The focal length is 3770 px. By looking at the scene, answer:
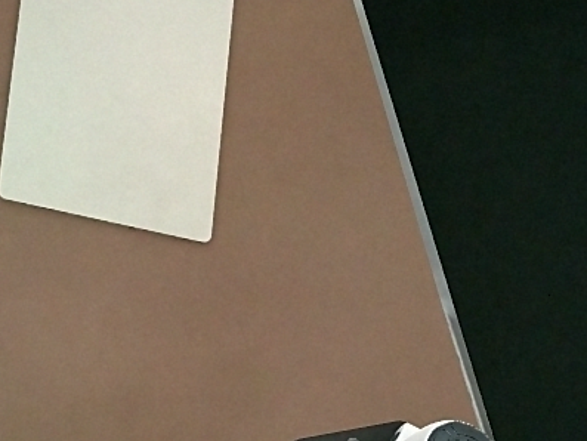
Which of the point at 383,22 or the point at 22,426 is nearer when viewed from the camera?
the point at 22,426

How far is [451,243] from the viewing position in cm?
468.9

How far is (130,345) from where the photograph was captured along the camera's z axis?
3653 millimetres

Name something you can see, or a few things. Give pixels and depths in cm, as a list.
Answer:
- white clipboard [101, 21]: 377.7 cm

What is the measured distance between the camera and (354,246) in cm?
378.0

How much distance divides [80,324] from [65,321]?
15 millimetres

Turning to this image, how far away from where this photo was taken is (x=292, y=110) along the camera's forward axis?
12.521 ft

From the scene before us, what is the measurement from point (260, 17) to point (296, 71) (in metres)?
0.068

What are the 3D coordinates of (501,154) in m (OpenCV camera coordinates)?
(0.264, -0.083, 4.765)

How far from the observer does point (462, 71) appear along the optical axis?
479.2 centimetres

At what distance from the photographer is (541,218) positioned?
4748 millimetres

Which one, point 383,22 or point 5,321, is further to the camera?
point 383,22

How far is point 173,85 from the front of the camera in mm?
3777

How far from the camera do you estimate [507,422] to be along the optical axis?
4.618 metres

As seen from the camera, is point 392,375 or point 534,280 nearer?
point 392,375

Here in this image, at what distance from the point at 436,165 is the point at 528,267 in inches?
6.76

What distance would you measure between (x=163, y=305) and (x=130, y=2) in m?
0.327

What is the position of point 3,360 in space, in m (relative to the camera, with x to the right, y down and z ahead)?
(-0.277, 0.134, 3.601)
